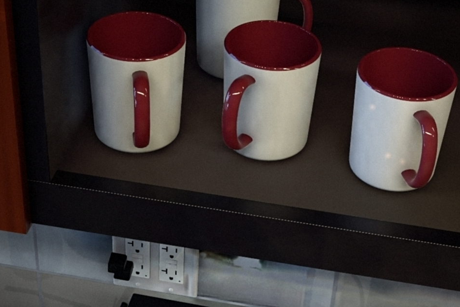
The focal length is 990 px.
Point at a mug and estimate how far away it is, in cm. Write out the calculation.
Position in the image: (397, 132)
Opposite edges: (379, 188), (413, 48)
Size in pixels = sqrt((413 - 379)^2 + (188 - 48)^2) = 144 px
Physical size ≈ 12.2 cm
Distance = focal length * physical size / size in pixels = 990 * 12.2 / 144 = 83.9 cm
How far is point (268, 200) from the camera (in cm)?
81.1
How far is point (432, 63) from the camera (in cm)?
83.3
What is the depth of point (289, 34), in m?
0.861
